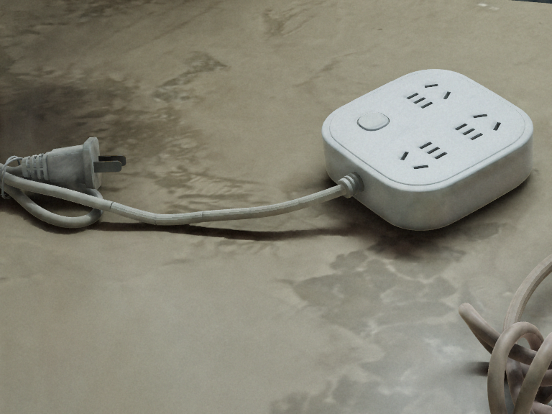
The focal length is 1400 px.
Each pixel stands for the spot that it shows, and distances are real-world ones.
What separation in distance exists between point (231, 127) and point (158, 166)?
0.175 ft

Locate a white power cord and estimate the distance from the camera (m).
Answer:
(241, 213), 0.752 m

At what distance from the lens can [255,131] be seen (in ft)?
2.724

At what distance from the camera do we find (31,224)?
783 mm

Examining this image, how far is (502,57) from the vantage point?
34.01 inches

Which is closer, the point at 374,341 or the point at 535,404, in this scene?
the point at 535,404

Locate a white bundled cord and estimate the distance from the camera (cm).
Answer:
(69, 180), 79.1 cm

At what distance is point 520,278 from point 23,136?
0.325 metres

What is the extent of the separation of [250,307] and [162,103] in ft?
0.662

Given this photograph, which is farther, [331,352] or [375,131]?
[375,131]

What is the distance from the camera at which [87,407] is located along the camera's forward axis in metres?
0.666

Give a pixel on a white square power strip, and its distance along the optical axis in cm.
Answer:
(429,134), 75.6 cm

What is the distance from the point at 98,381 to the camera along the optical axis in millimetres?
679

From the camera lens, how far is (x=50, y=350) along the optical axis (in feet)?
2.297

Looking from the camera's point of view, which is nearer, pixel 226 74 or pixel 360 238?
pixel 360 238

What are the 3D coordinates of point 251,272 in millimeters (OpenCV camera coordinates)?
(-13, 34, 730)

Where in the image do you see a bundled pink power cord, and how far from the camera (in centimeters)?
(532, 362), 59.2 centimeters

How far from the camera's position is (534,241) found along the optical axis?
724mm

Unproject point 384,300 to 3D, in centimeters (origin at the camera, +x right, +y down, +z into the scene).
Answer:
(5.4, 4.7, 70.1)

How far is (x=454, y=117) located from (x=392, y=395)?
0.185 metres

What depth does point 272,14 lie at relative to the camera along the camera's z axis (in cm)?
93.6
